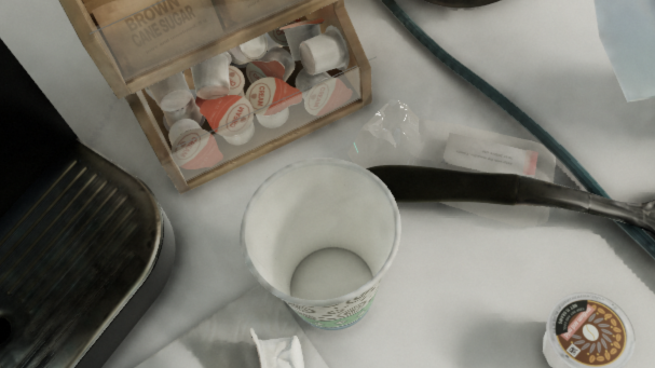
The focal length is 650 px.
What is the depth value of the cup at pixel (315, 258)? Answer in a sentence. From where the picture was taken, the cup at pixel (315, 258) is about 464 millimetres away.
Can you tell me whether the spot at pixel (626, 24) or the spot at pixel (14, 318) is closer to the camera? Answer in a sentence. The nearer to the camera, of the spot at pixel (626, 24) and the spot at pixel (14, 318), is the spot at pixel (626, 24).
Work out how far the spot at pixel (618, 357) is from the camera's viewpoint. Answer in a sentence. Seen from the camera, the spot at pixel (618, 357) lies at a depth of 385 millimetres.
